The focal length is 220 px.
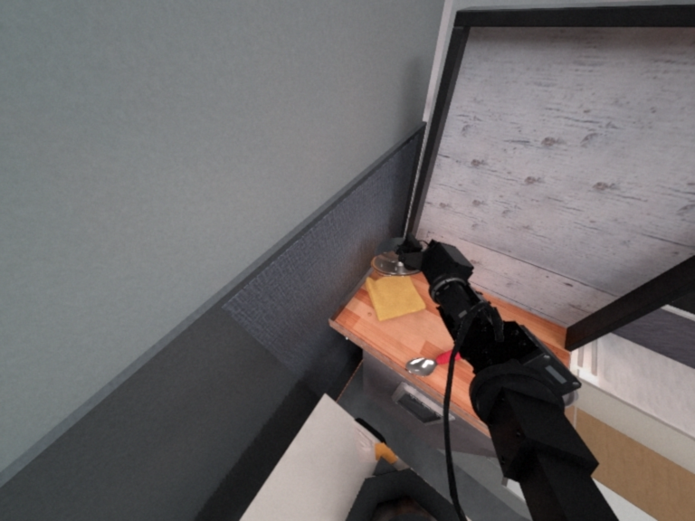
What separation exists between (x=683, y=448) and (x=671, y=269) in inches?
13.19

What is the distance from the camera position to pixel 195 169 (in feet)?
0.527

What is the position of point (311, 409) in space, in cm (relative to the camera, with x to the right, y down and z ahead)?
(-11.4, 47.5, 70.3)

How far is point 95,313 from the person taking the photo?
0.149 meters

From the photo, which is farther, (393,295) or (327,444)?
(393,295)

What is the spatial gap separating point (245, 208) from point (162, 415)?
0.730 feet

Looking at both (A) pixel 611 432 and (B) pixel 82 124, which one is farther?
(A) pixel 611 432

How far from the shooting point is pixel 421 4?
290mm

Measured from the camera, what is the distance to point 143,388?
19.0cm

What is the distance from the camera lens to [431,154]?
33.8cm

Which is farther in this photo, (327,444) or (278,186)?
(327,444)

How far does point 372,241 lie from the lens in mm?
491

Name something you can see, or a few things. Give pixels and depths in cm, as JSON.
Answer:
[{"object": "spoon", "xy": [429, 366], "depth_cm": 40.7}, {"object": "yellow towel", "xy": [381, 292], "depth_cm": 50.3}]

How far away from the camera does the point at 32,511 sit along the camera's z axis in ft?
0.524

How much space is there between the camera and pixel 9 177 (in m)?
0.101

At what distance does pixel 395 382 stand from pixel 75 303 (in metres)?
0.553

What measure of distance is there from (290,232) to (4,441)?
0.247m

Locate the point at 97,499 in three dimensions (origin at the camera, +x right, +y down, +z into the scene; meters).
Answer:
(-0.227, 0.217, 0.200)
